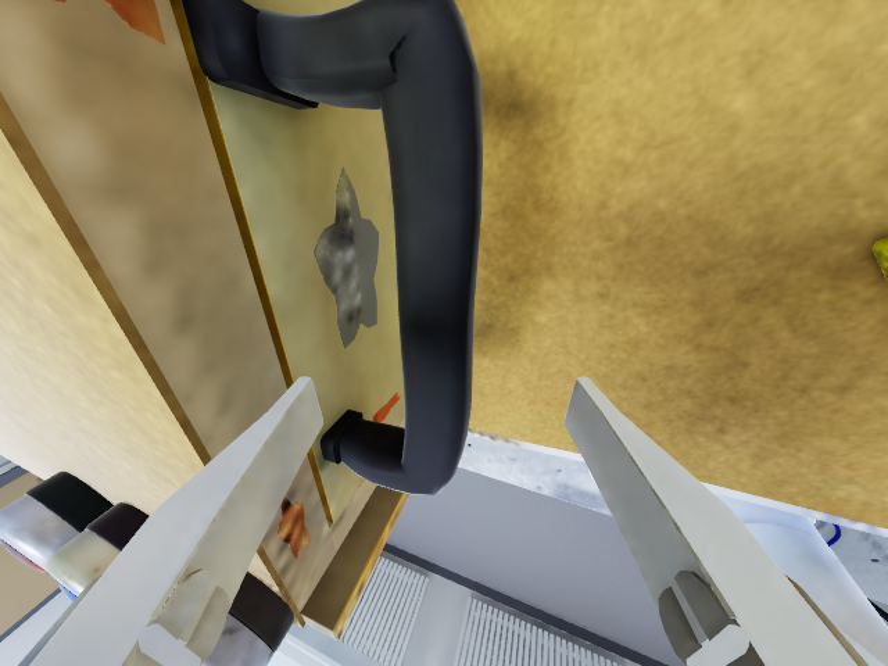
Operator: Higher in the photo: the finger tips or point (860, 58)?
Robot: point (860, 58)
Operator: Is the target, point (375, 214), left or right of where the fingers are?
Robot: left
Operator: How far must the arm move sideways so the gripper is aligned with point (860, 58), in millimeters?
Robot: right: 221 millimeters
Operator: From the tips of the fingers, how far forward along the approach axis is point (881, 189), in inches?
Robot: around 4.7 inches
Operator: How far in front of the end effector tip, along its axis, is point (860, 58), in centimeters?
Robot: around 13.3 centimeters
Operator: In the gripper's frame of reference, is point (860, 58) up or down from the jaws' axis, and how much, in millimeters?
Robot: up: 117 millimeters
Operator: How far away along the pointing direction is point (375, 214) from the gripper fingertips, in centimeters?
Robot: around 13.7 centimeters
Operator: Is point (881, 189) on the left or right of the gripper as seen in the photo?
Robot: right
